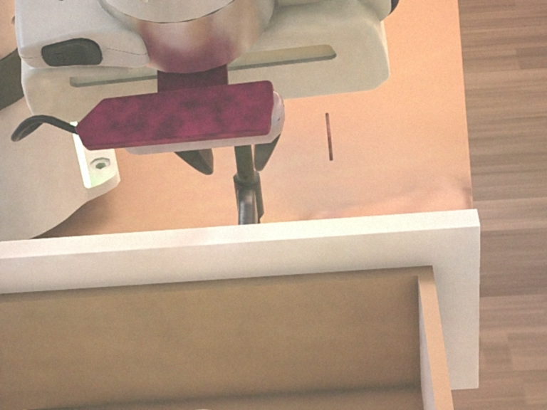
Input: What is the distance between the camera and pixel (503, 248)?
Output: 2.17 meters
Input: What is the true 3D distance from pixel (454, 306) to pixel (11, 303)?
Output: 0.29 meters
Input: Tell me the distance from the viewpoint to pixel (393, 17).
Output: 1.23 meters
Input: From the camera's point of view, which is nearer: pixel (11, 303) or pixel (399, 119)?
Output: pixel (11, 303)
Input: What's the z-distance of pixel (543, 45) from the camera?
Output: 2.66 meters
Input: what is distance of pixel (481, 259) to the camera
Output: 2.15 meters
